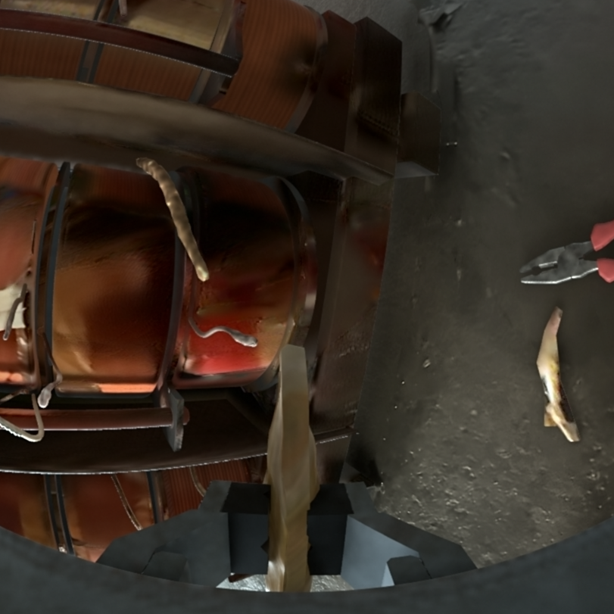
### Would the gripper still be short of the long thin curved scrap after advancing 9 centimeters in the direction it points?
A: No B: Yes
B: Yes

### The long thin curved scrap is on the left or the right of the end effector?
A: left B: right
B: right

